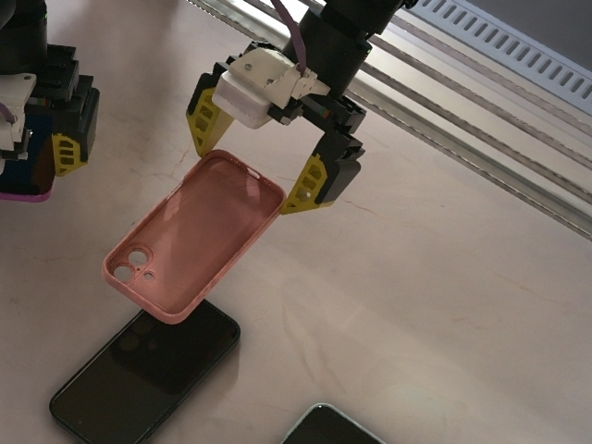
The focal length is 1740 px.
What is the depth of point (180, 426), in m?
1.292
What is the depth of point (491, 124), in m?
1.461
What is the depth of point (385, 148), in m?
1.445
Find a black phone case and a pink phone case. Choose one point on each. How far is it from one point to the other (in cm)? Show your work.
Black phone case: pixel (161, 420), depth ≈ 128.4 cm
Pink phone case: pixel (191, 241), depth ≈ 131.3 cm
Offset across the image ≈ 13.3 cm
Depth offset = 131.3 − 128.4 = 2.9 cm
Straight-line distance = √(offset across the image² + depth offset²) = √(13.3² + 2.9²) = 13.6 cm
